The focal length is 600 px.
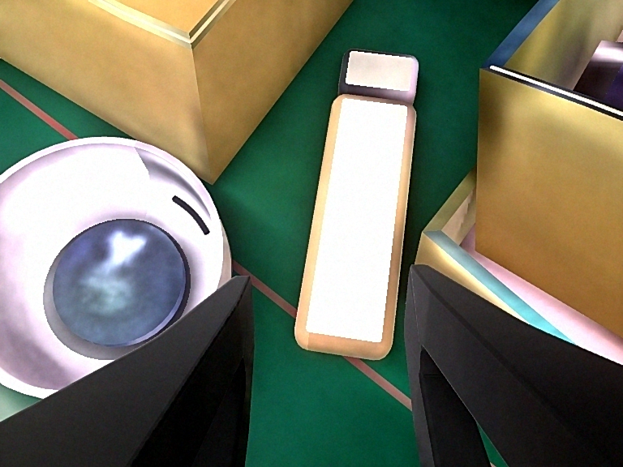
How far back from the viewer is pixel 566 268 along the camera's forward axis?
12.7cm

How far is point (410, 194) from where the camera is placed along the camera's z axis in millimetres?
175

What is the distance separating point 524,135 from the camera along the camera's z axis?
11.2 cm

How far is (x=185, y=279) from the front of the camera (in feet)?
0.535

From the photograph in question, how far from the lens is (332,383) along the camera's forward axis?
0.509ft

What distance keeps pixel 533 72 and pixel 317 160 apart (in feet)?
0.242

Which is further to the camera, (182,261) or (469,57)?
(469,57)

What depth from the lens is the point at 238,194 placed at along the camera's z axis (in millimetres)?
175

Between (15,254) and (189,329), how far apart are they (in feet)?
0.366

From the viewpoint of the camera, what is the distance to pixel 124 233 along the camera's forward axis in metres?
0.165

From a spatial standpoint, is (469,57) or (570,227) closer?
(570,227)

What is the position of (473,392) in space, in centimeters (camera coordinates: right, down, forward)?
(1.7, 1.7, 6.4)

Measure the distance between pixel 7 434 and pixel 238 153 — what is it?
0.459ft

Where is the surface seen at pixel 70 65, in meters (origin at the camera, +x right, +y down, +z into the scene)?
(-0.067, -0.047, 0.166)

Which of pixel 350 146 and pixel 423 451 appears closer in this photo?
pixel 423 451

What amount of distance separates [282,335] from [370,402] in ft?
0.094

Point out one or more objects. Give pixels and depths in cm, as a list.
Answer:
- white elongated block (363, 315): 15.0 cm

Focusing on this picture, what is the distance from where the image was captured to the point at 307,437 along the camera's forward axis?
15.0cm
